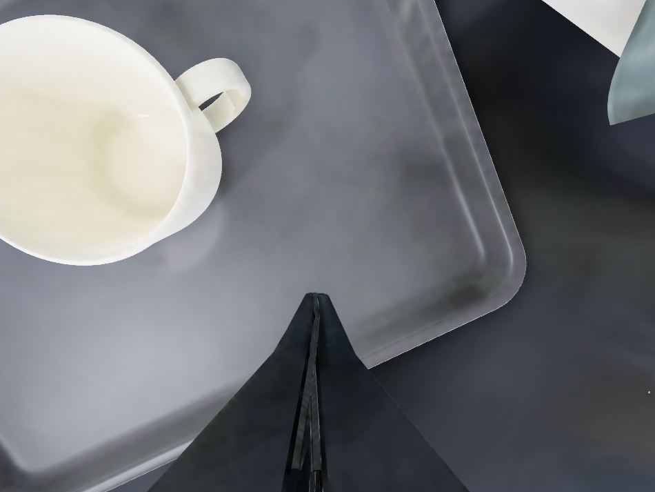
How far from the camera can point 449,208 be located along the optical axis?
196 mm

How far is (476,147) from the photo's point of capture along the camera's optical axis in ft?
0.569

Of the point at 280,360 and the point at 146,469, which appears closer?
the point at 280,360

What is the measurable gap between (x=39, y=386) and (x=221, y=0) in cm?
25.2

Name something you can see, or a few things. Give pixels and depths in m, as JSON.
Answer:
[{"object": "cream cup", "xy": [51, 97], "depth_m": 0.146}]

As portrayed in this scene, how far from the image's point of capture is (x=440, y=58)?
0.166m

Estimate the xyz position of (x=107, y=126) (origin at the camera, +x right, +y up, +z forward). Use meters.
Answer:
(-0.117, 0.064, 0.173)

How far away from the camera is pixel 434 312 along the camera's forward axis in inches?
7.69

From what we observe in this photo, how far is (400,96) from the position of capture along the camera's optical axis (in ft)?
0.604

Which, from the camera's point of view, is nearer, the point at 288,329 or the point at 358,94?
the point at 288,329

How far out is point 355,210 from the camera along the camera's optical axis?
194 millimetres

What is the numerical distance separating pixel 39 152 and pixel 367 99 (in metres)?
0.166

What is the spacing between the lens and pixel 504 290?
0.187 metres

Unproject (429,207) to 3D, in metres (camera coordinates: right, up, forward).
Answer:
(0.063, 0.024, 0.195)

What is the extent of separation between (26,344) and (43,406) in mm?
41

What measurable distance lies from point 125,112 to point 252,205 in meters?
0.080

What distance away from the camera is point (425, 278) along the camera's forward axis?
0.202 m

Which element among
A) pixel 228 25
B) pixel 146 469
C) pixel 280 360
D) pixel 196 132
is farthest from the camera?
pixel 146 469
